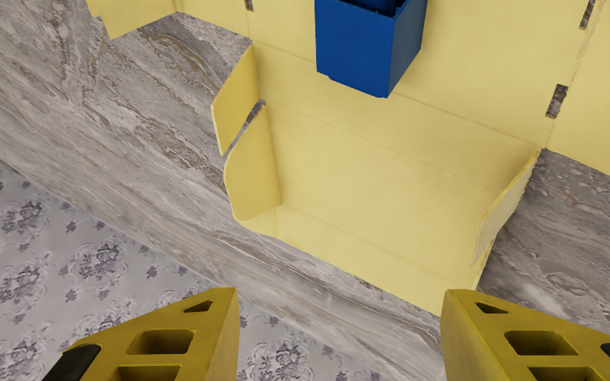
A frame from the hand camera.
Input: Depth reading at pixel [449, 20] (meters)?
Output: ~0.243 m
Input: How far away does pixel [557, 107] sit from the point where this was shot (meters)?
Output: ~0.250 m
Input: Which sits closer to the camera, pixel [256, 40] or pixel [427, 39], in this frame?
Output: Pixel [427, 39]
Input: I need the actual distance from pixel [491, 140] to pixel [427, 39], not the on-screen one. Give it in meters.
Output: ~0.056 m
Input: How far away from the viewer does pixel [269, 71] sit (meters)?
Output: ~0.326 m
